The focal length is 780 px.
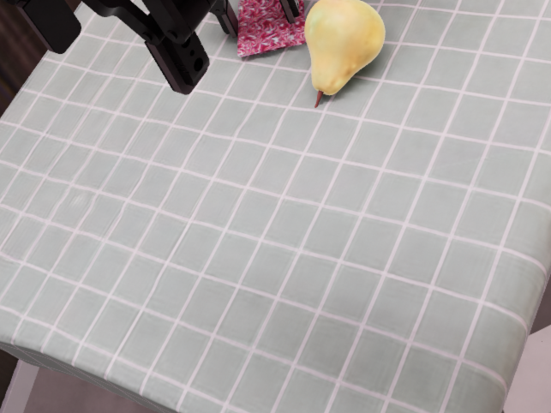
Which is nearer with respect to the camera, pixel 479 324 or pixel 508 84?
pixel 479 324

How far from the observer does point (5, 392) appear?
119.6 cm

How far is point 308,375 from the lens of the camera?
0.605m

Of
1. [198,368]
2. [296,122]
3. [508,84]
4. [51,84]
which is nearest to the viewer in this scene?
[198,368]

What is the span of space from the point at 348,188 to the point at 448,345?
0.167 meters

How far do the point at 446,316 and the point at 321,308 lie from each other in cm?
9.6

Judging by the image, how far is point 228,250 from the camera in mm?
689

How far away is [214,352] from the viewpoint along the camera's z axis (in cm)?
63.9

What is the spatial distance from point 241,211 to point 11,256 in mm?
242

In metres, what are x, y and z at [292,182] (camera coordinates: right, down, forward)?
(0.015, -0.022, 0.708)

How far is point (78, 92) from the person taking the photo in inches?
33.85

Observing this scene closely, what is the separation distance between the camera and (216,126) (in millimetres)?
772

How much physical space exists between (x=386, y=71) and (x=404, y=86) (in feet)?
0.089

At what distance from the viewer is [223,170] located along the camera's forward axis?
0.739m

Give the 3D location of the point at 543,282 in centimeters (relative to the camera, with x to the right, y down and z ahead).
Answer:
(20.2, 5.7, 61.2)

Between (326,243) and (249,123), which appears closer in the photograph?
(326,243)

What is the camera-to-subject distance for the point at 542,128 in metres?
0.659

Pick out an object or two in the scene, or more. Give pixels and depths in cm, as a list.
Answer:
- pink patterned rectangle (260, 21): 82.5 cm
- yellow pear (333, 35): 70.7 cm
